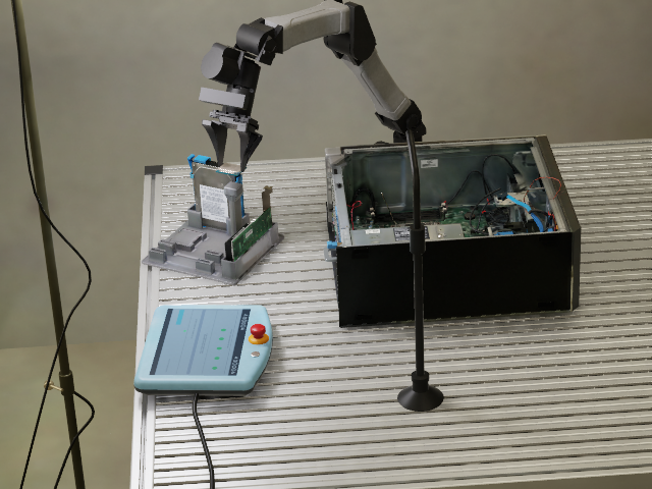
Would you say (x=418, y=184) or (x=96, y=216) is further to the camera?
(x=96, y=216)

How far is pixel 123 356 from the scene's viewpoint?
4.849 metres

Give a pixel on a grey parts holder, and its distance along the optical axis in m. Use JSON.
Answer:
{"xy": [196, 240], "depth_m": 3.801}

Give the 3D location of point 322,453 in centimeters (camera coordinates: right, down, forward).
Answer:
(-0.6, 35.4, 317.3)

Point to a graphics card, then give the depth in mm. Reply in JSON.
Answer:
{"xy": [238, 241], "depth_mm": 3674}

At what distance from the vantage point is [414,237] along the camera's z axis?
313.0cm

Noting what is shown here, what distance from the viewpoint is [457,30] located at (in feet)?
14.889

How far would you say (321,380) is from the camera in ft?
11.060

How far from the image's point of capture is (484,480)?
3.090 metres

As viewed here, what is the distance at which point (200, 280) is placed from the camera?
369.0 centimetres

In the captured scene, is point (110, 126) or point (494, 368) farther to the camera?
point (110, 126)

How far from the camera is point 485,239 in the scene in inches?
135.56

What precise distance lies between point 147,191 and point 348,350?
30.88 inches

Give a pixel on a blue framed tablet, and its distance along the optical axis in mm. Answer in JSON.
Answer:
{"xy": [180, 337], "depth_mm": 3420}

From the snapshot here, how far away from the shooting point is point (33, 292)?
189.96 inches

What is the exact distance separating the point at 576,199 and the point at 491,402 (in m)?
0.770

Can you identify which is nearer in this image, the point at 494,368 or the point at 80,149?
the point at 494,368

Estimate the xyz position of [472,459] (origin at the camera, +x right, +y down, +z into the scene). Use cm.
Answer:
(24.5, 36.1, 314.0)

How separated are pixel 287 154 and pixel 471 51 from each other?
52.2 centimetres

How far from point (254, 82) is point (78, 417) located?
1316 mm
